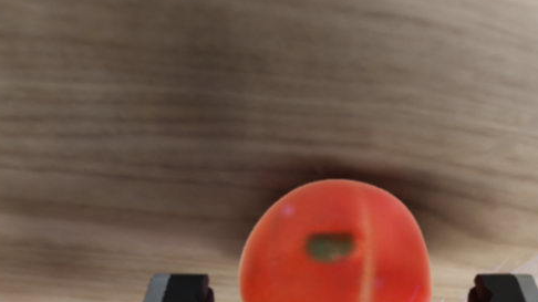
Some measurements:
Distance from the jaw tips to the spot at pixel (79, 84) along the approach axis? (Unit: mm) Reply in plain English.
It's 33 millimetres.
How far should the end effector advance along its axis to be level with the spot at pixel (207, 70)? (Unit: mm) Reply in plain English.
33 millimetres or so.
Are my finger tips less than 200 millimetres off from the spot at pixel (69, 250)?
yes
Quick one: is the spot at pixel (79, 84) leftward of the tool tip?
yes
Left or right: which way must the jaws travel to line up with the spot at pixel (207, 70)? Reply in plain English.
Should be left.
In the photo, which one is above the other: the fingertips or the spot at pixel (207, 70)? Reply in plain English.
In the photo, the spot at pixel (207, 70) is above the fingertips.
